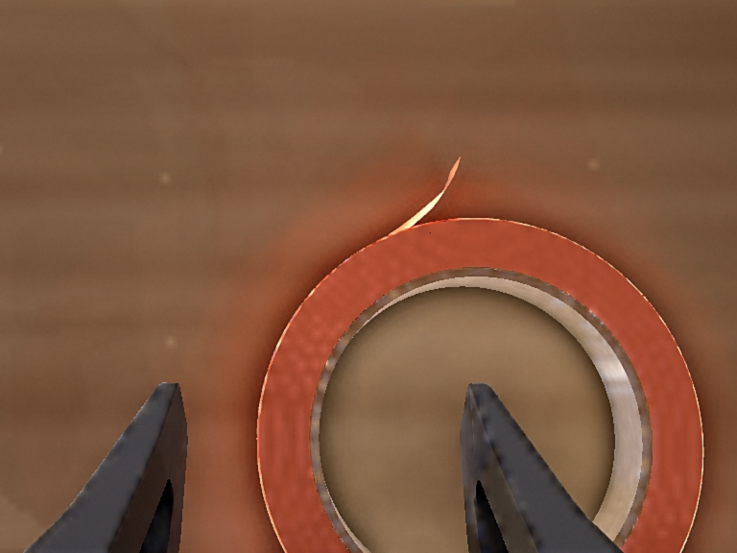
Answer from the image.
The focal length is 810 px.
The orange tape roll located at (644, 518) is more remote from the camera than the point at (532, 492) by 7.9 centimetres.
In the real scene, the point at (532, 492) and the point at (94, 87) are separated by 15.6 centimetres, point to point.
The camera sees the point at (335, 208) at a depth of 20.5 centimetres.
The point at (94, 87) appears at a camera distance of 20.5 centimetres.
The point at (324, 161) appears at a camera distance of 20.7 centimetres.
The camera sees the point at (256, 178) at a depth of 20.5 centimetres.
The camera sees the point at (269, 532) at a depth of 19.2 centimetres.
